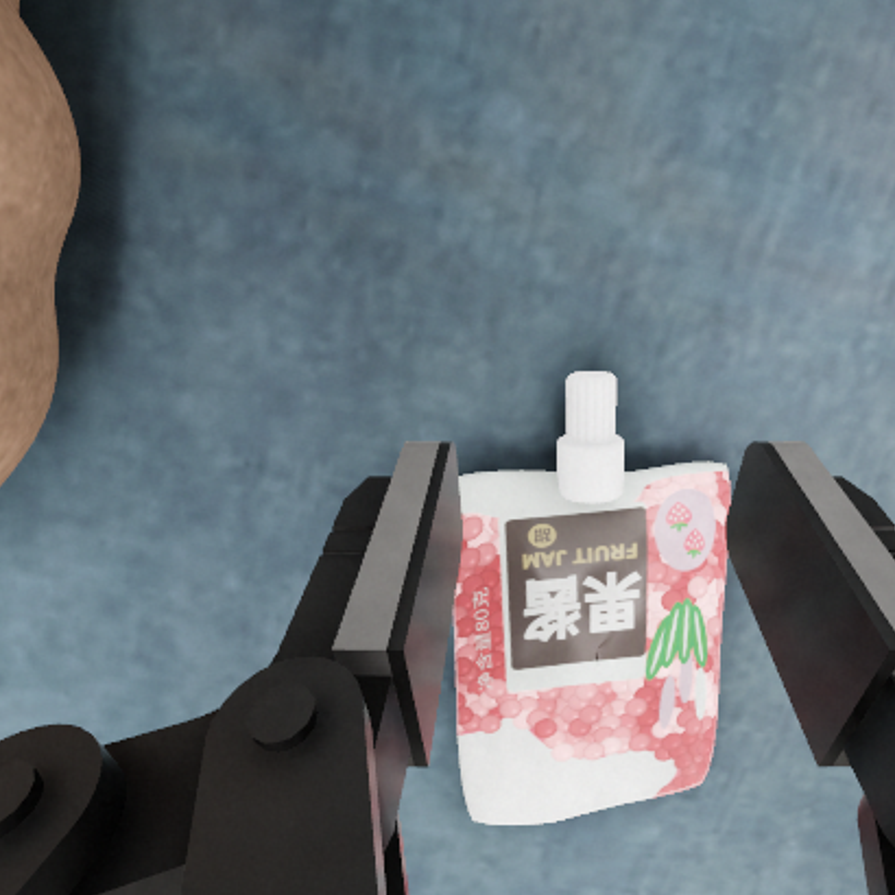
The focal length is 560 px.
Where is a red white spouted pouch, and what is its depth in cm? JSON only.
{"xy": [590, 540], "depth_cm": 15.9}
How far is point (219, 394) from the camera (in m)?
0.165
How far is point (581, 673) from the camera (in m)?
0.168
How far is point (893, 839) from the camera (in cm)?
5.4
